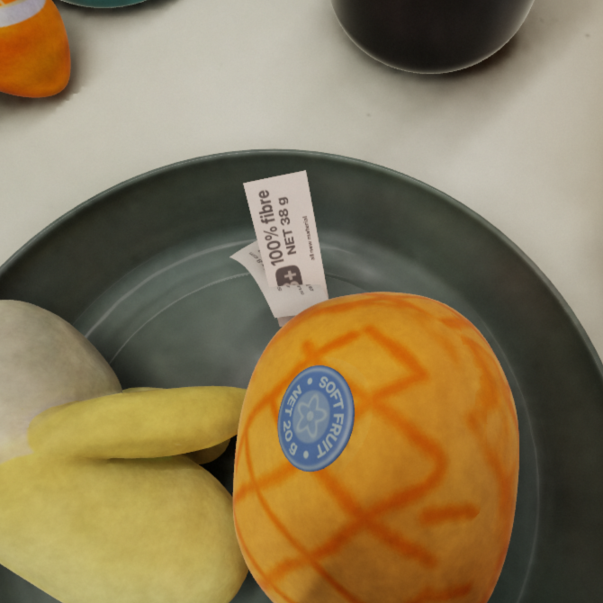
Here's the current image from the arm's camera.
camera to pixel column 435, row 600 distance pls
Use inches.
2.7
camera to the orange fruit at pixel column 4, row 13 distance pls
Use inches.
7.8
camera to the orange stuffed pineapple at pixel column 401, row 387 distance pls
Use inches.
3.1
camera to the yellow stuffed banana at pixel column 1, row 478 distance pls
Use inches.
4.1
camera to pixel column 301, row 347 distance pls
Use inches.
3.8
